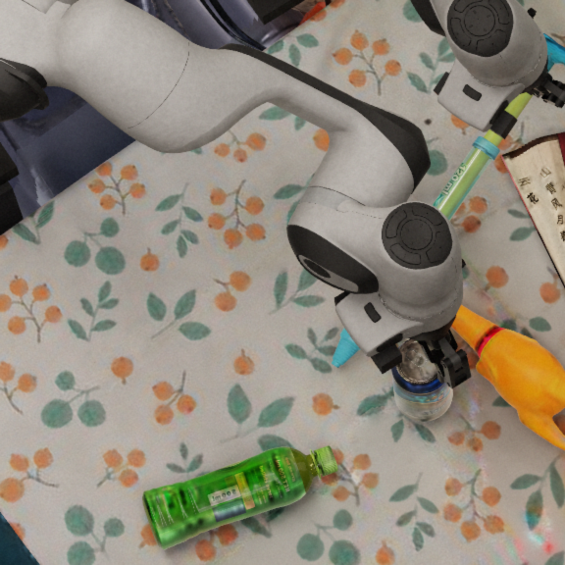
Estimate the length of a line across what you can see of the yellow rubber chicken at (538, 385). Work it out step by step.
True size ≈ 7.0 cm
Edges: (514, 407), (561, 366)
Size in the image = sqrt((561 - 514)^2 + (407 - 366)^2) = 62 px
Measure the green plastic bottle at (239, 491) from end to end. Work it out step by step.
True size ≈ 19.7 cm
Edges: (149, 522), (319, 465)
Size in the image = sqrt((319 - 149)^2 + (522 - 465)^2) = 179 px
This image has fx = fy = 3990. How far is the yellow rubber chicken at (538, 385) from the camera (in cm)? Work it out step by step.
Distance from the camera = focal length * true size / size in the image = 3990 * 7.0 / 62 = 450.5 cm
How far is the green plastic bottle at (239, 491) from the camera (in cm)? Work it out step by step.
Distance from the camera = focal length * true size / size in the image = 3990 * 19.7 / 179 = 439.1 cm
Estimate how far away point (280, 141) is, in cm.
453.8
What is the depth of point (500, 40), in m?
4.107
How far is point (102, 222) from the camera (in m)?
4.507
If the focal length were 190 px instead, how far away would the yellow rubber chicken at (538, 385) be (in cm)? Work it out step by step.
Distance from the camera = focal length * true size / size in the image = 190 * 7.0 / 62 = 21.5 cm
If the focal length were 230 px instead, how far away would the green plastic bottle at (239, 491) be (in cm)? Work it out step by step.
Distance from the camera = focal length * true size / size in the image = 230 * 19.7 / 179 = 25.3 cm
